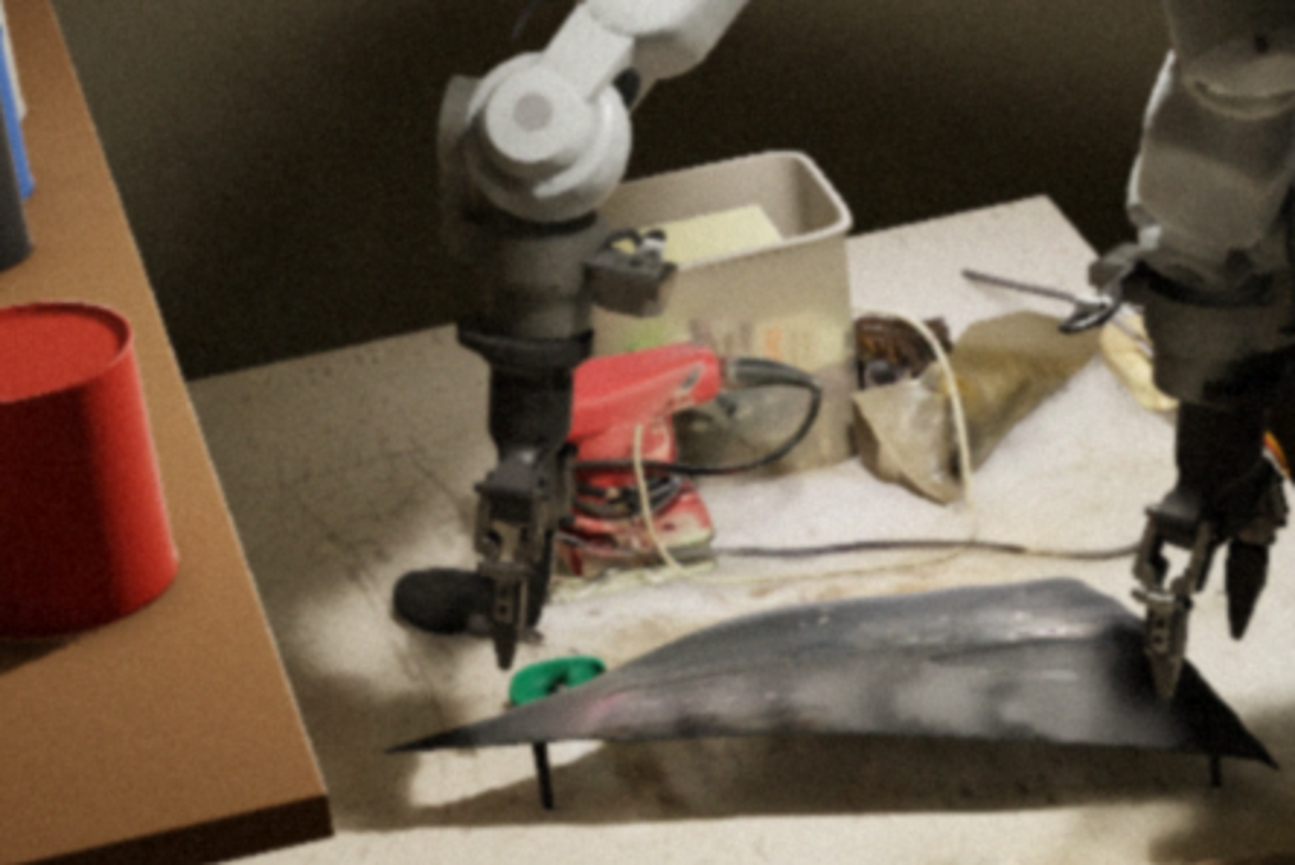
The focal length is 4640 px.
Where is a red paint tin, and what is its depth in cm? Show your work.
Location: (62, 540)
Endpoints: (2, 309), (76, 634)
Span in the image = √((76 − 2)² + (634 − 309)²) = 333 px
Physical span ≈ 16.0 cm
Distance = focal length × physical span ÷ span in the image = 4640 × 16.0 ÷ 333 = 222.9 cm
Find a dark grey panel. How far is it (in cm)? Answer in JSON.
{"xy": [1066, 642], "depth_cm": 269.0}
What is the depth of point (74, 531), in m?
2.094
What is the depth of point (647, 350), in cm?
299.4
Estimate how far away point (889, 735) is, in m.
2.669
